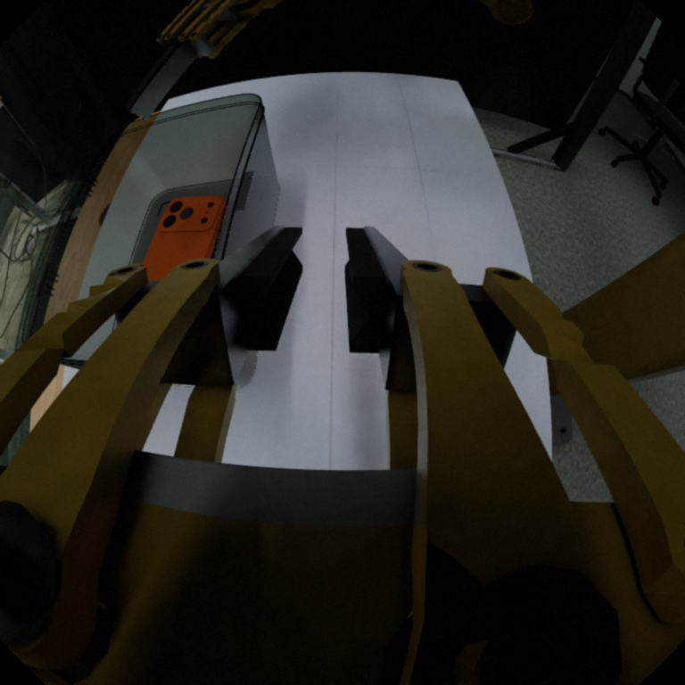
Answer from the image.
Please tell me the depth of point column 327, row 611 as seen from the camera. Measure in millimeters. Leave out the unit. 14
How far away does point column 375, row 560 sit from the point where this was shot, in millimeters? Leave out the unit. 17
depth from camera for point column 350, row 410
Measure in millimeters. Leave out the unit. 237
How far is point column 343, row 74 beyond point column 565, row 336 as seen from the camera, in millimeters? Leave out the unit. 326
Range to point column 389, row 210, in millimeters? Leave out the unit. 285
